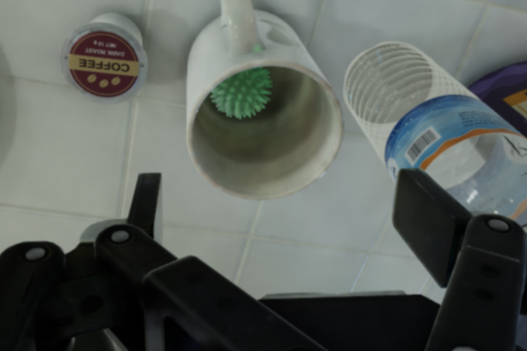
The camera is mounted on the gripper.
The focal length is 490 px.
- Depth estimate for the small sealed cup, please.
[A] 27 inches
[B] 11 inches
[C] 18 inches
[D] 7 inches
- B
- I'm about to grab the small sealed cup. How wide is it? (Unit: inches) Roughly is fine.
- 2 inches
